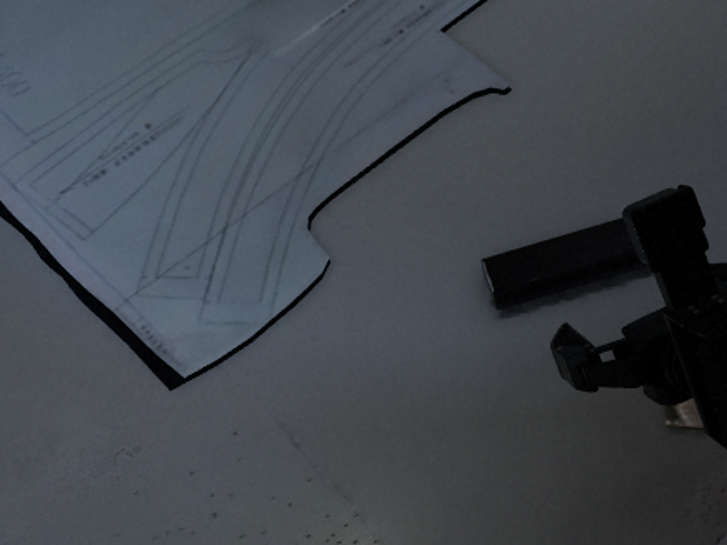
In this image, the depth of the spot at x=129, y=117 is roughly 175cm.
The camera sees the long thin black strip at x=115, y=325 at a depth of 161cm.
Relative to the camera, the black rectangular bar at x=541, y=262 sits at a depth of 155cm.
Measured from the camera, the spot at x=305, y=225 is 164cm away.
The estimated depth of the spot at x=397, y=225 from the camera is 163cm.
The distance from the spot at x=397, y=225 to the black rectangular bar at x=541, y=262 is 14cm.
